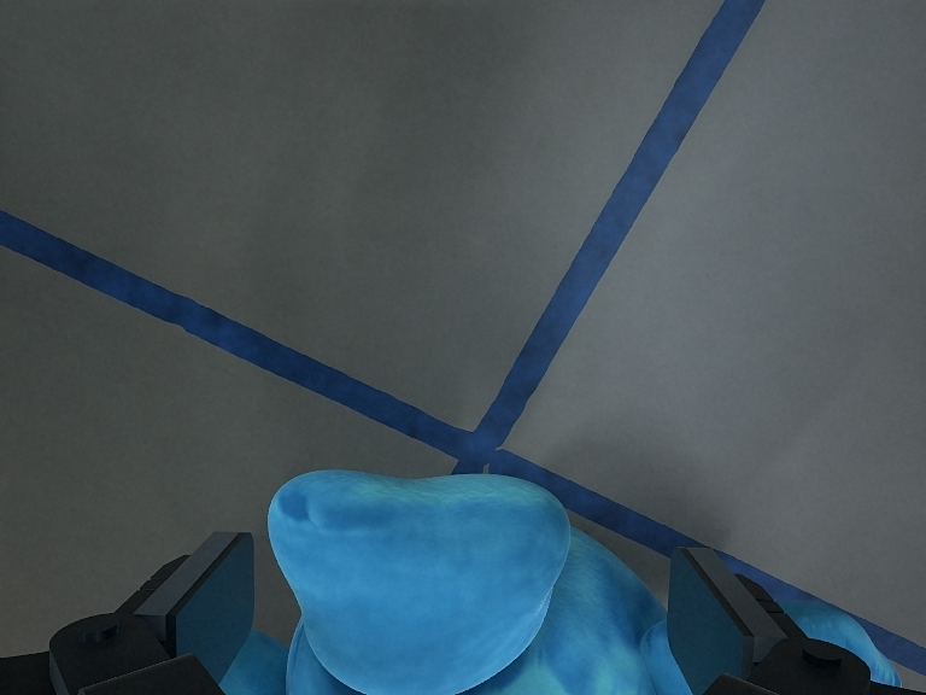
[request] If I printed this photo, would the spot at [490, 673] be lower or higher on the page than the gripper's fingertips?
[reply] Lower
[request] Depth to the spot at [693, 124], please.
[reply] Approx. 18.8 cm
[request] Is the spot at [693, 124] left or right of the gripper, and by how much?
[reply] Right: 6.2 cm
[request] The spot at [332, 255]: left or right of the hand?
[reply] Left
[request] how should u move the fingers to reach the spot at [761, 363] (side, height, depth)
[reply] Right: 8.9 cm, then up: 3.6 cm, then forward: 6.6 cm
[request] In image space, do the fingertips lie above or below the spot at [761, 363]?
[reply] Below
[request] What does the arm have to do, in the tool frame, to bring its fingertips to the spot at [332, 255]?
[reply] Left: 3.8 cm, then up: 6.8 cm, then forward: 6.0 cm
